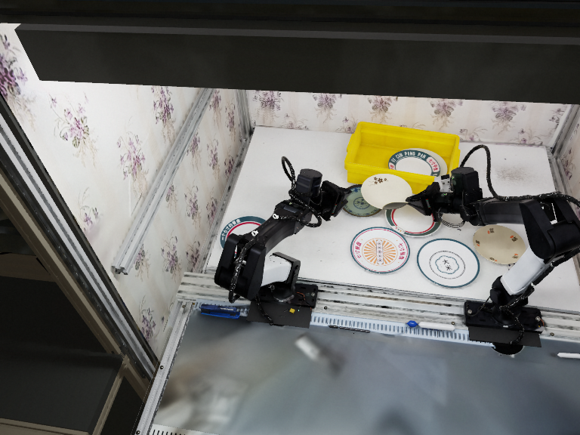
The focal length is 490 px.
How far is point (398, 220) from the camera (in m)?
1.594

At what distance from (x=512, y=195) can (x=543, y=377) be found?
65.2cm

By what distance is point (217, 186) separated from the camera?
1765 mm

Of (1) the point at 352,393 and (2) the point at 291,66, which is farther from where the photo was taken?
(1) the point at 352,393

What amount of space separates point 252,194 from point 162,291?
1.695ft

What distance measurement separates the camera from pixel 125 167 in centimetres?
109.8

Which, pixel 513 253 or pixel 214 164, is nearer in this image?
pixel 513 253

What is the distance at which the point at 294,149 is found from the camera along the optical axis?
6.147 ft

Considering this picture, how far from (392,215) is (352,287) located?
29.6 cm

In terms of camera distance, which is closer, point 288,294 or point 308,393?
point 308,393

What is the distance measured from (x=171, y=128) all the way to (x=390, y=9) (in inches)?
36.93

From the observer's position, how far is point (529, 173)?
1.713 metres

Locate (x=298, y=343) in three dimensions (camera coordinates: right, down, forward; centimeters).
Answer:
(2.4, 34.4, 132.2)

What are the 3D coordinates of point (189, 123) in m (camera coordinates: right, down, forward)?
(-0.287, -0.268, 1.385)

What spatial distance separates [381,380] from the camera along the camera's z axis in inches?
48.88

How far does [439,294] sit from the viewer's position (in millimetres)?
1408

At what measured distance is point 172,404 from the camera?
1.232 m
